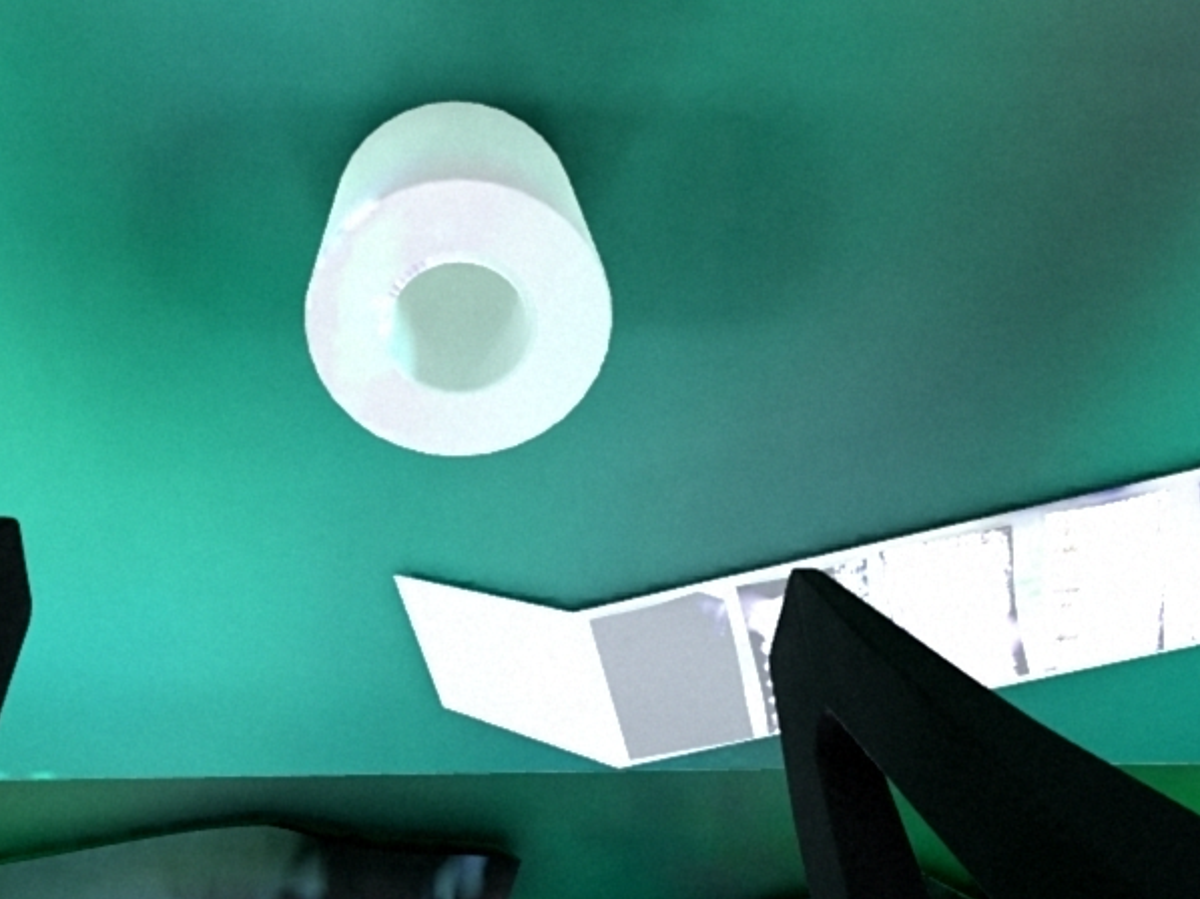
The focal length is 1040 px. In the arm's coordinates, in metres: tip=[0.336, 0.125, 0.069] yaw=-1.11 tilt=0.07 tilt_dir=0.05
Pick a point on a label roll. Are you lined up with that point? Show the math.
Label roll: pixel (478, 207)
Where the gripper would land: (422, 191)
Error right in the image ≈ 0.010 m
Error up in the image ≈ 0.017 m
Image right, in the arm's axes = (cos(yaw), sin(yaw)) = (cos(-1.11), sin(-1.11)) = (0.445, -0.896)
Image up, in the arm's axes = (-sin(yaw), cos(yaw)) = (0.896, 0.445)
Move = error right × image right + error up × image up = 0.010 × (0.445, -0.896) + 0.017 × (0.896, 0.445) = (0.020, -0.001) m
New position = tip + move = (0.336, 0.125) + (0.020, -0.001) = (0.356, 0.124) m
Distance to move = √(0.020² + (-0.001)²) = 0.02002 m
Lined up (within 0.02 m)? 0.02002 ≥ 0.02, so no
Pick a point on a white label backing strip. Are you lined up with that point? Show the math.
White label backing strip: pixel (562, 701)
Where the gripper would land: (422, 191)
Error right in the image ≈ 0.050 m
Error up in the image ≈ -0.154 m
Image right, in the arm's axes = (cos(yaw), sin(yaw)) = (cos(-1.11), sin(-1.11)) = (0.445, -0.896)
Image up, in the arm's axes = (-sin(yaw), cos(yaw)) = (0.896, 0.445)
Move = error right × image right + error up × image up = 0.050 × (0.445, -0.896) + (-0.154) × (0.896, 0.445) = (-0.116, -0.113) m
New position = tip + move = (0.336, 0.125) + (-0.116, -0.113) = (0.220, 0.012) m
Distance to move = √((-0.116)² + (-0.113)²) = 0.162 m
Lined up (within 0.02 m)? 0.162 ≥ 0.02, so no
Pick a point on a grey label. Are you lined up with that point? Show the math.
Grey label: pixel (685, 653)
Where the gripper would land: (422, 191)
Error right in the image ≈ 0.083 m
Error up in the image ≈ -0.133 m
Image right, in the arm's axes = (cos(yaw), sin(yaw)) = (cos(-1.11), sin(-1.11)) = (0.445, -0.896)
Image up, in the arm's axes = (-sin(yaw), cos(yaw)) = (0.896, 0.445)
Move = error right × image right + error up × image up = 0.083 × (0.445, -0.896) + (-0.133) × (0.896, 0.445) = (-0.082, -0.134) m
New position = tip + move = (0.336, 0.125) + (-0.082, -0.134) = (0.254, -0.009) m
Distance to move = √((-0.082)² + (-0.134)²) = 0.157 m
Lined up (within 0.02 m)? 0.157 ≥ 0.02, so no
